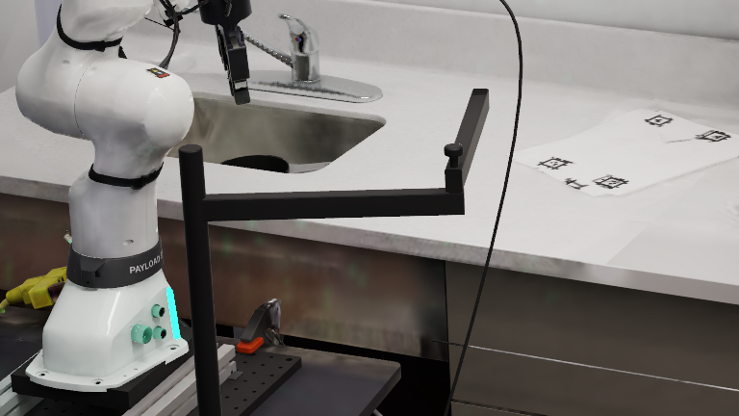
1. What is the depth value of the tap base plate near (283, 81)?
4.5 m.
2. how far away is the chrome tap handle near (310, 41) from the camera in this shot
4.5 m.
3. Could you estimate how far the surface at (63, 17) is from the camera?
3.7 m.
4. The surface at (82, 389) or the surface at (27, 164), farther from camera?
The surface at (27, 164).
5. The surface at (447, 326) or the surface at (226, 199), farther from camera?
The surface at (447, 326).
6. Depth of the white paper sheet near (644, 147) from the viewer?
4.2 m.
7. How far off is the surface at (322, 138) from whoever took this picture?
4.5 m.
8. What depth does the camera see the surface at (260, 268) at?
4.1 m.
